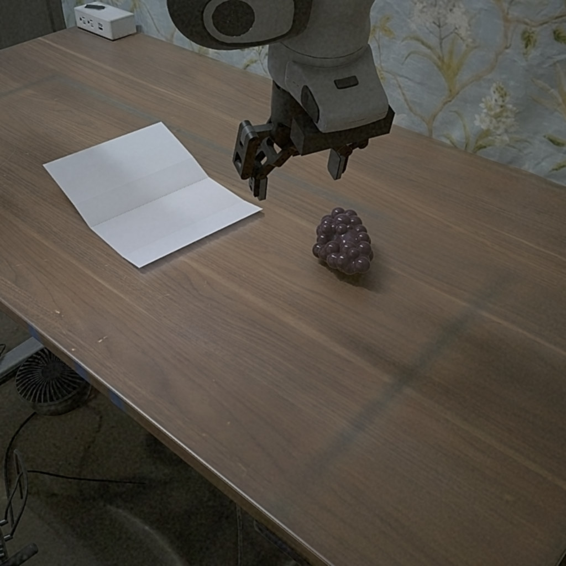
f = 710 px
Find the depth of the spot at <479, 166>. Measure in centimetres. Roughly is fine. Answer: It's 118 cm away.
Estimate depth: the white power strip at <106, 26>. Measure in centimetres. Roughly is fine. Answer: Somewhere near 161 cm.
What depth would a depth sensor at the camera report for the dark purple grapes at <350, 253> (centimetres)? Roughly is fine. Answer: Approximately 92 cm.
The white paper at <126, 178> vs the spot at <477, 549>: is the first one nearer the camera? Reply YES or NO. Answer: NO.
